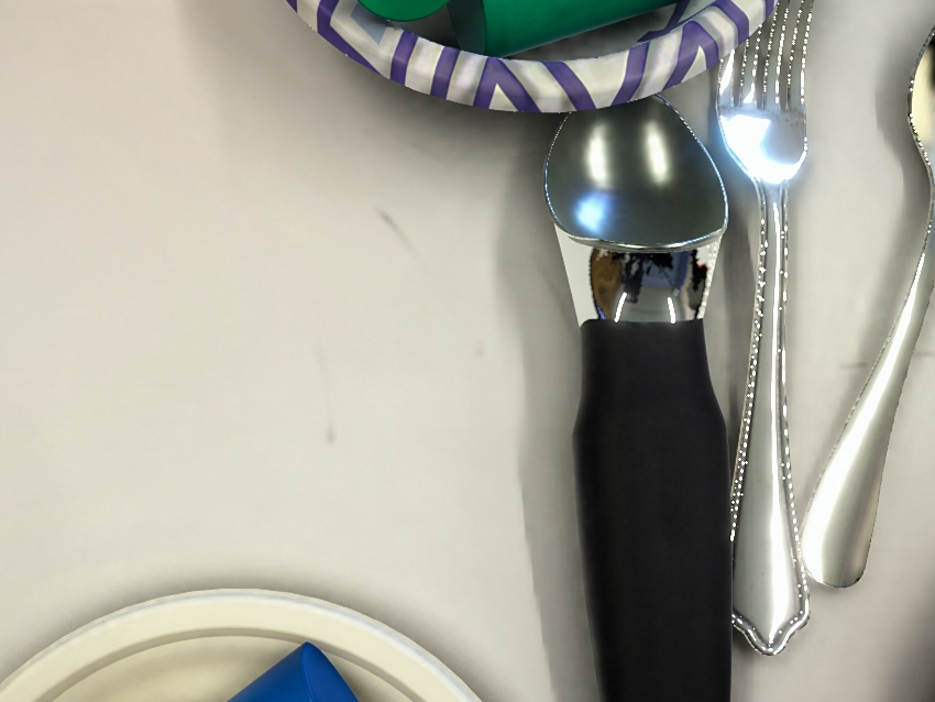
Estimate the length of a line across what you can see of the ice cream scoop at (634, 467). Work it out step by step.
Physical span ≈ 3.5 cm
Endpoints: (573, 474), (729, 458)
Span in the image = √((729 - 573)² + (474 - 458)²) = 157 px
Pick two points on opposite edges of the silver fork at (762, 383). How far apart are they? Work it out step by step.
Physical span ≈ 15.8 cm
Endpoints: (761, 653), (764, 67)
Span in the image = √((764 - 761)² + (653 - 67)²) = 586 px
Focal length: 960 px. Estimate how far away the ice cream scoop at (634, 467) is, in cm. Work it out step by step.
Distance = focal length · physical span / span in the image = 960 · 3.5 / 157 = 21.4 cm
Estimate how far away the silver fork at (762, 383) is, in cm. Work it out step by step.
Distance = focal length · physical span / span in the image = 960 · 15.8 / 586 = 25.9 cm
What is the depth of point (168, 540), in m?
0.24
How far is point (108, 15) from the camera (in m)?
0.27
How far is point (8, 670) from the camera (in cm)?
22.9
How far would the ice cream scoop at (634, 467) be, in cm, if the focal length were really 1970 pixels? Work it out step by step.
Distance = focal length · physical span / span in the image = 1970 · 3.5 / 157 = 43.9 cm
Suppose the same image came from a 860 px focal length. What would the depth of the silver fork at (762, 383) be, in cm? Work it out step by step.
Distance = focal length · physical span / span in the image = 860 · 15.8 / 586 = 23.2 cm
